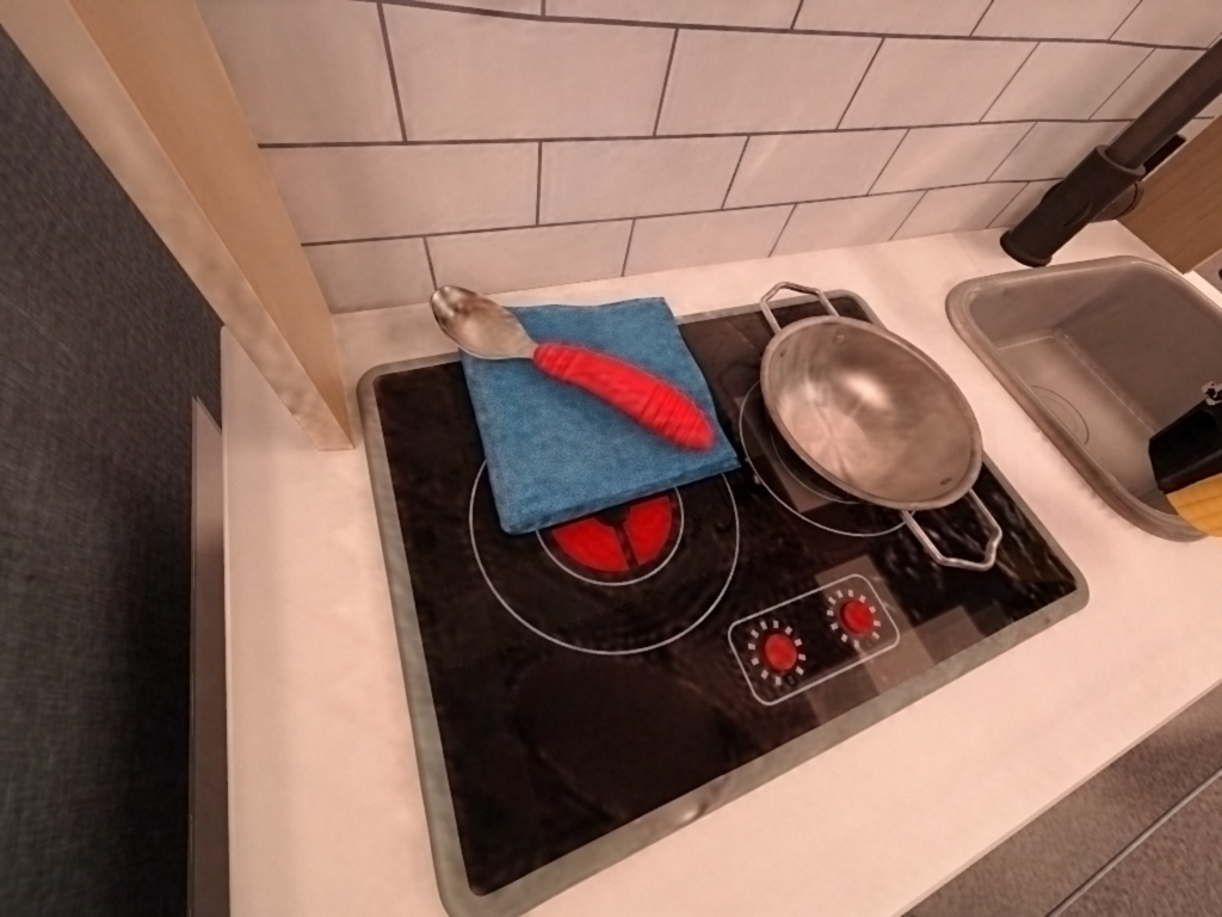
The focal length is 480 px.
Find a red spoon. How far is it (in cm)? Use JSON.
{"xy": [678, 417], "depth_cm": 19.0}
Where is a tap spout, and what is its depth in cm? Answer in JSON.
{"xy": [1156, 127], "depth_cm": 26.9}
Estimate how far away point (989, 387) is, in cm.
26.9
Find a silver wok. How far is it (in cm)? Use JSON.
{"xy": [855, 380], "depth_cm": 23.5}
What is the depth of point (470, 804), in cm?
13.7
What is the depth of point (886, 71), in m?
0.21
